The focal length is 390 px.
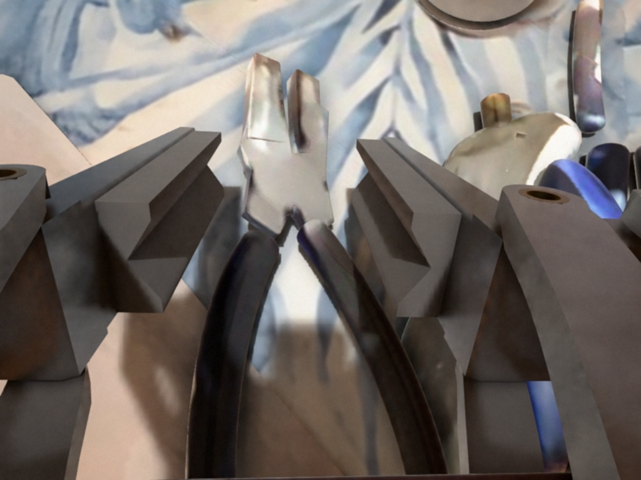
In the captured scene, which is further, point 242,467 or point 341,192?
point 341,192

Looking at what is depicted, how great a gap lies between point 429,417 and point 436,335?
2.6 cm

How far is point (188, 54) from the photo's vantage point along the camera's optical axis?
162mm

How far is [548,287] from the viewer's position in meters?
0.030

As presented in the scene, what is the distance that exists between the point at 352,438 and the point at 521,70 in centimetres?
16.0

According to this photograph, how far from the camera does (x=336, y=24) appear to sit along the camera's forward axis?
16.7 centimetres

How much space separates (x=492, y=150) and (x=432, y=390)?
0.282 feet

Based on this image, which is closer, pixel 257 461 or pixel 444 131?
pixel 257 461

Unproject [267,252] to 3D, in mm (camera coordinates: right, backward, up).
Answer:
(-17, -128, -4)

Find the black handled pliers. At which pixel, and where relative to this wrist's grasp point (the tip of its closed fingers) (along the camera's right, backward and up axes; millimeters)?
(273, 169), offset (-7, -16, 2)

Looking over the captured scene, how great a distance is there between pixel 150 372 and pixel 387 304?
85 millimetres

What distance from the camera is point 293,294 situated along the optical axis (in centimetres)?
14.2

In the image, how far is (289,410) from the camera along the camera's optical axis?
0.132 meters

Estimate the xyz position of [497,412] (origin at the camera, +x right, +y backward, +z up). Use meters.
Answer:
(0.024, -0.052, -0.023)

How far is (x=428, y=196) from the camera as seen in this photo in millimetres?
67

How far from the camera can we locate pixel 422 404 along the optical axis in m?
0.115

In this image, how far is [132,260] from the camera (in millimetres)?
62

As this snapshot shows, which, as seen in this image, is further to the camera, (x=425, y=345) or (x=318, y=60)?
(x=318, y=60)
